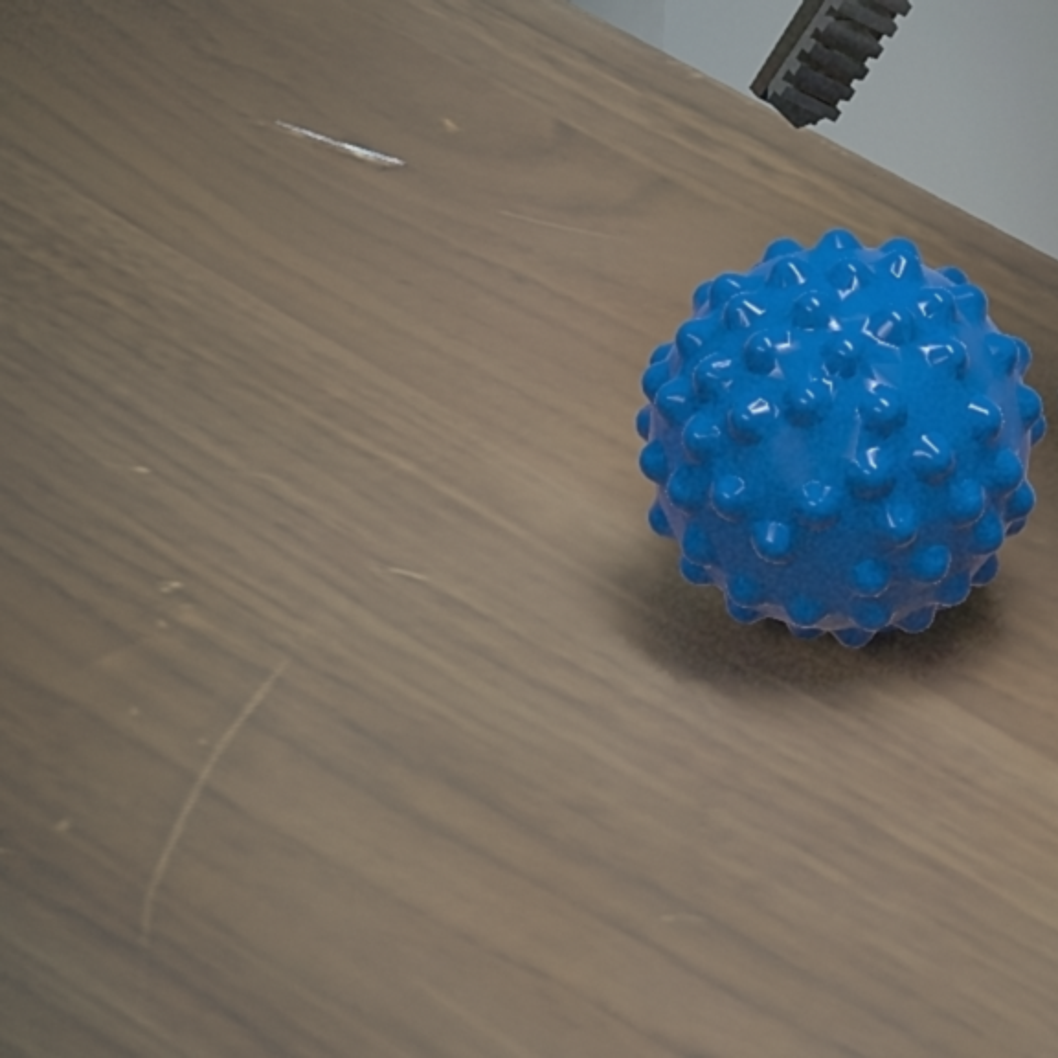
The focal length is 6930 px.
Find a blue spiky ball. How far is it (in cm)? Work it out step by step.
Location: (761, 423)
Endpoints: (808, 639), (867, 248)
Span in pixels = sqrt((867 - 808)^2 + (639 - 248)^2) = 395 px
Actual span ≈ 6.0 cm
Depth = focal length * actual span / span in pixels = 6930 * 6.0 / 395 = 105.3 cm
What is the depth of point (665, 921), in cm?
99.4
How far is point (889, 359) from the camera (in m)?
1.03
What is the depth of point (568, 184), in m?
1.17
